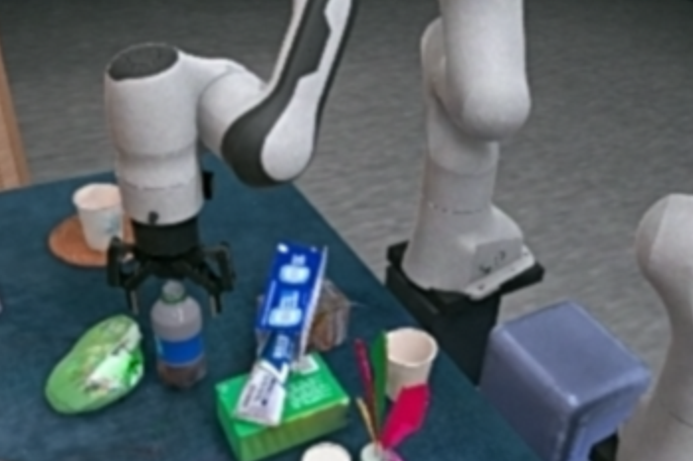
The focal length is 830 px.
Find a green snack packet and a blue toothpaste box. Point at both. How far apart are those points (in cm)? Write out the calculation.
Green snack packet: at (101, 357), depth ≈ 106.5 cm
Blue toothpaste box: at (297, 276), depth ≈ 114.7 cm
Gap across the image ≈ 25.8 cm
Depth gap = 114.7 − 106.5 = 8.2 cm
Total distance = √(gap across the image² + depth gap²) = √(25.8² + 8.2²) = 27.1 cm
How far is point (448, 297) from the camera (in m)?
1.290
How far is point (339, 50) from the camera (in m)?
0.874
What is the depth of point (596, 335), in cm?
127.3
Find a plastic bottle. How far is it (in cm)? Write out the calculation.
Position in the image: (177, 341)
Edge pixels: (154, 336), (201, 332)
Apparent span = √((201 − 154)² + (336 − 332)²) = 47 px
Physical span ≈ 5.7 cm
Distance from the camera = focal length × physical span ÷ apparent span = 830 × 5.7 ÷ 47 = 100.7 cm
